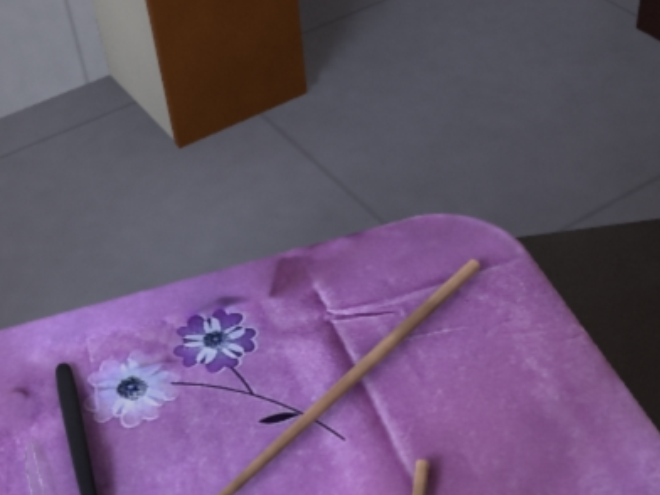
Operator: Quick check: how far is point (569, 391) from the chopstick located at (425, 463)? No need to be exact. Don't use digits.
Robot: Ten centimetres.
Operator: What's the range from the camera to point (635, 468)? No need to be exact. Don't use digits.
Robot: Fifty-seven centimetres.
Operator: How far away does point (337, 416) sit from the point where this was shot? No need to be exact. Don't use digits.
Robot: Sixty centimetres.
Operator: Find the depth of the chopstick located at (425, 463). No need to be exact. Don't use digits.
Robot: Fifty-seven centimetres.
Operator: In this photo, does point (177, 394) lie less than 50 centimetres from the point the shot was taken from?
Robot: Nope.
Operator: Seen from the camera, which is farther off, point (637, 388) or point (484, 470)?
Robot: Point (637, 388).
